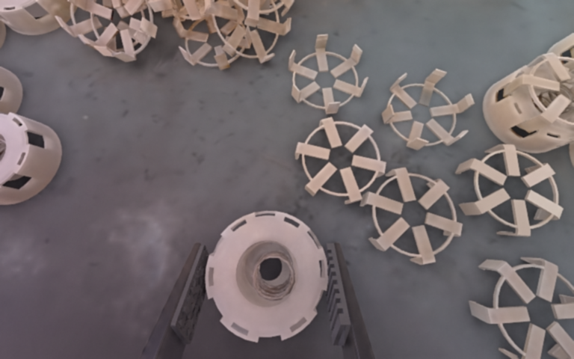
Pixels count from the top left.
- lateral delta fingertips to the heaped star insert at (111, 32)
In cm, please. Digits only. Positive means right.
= -13.2
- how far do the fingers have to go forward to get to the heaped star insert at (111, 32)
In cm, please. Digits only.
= 14.0
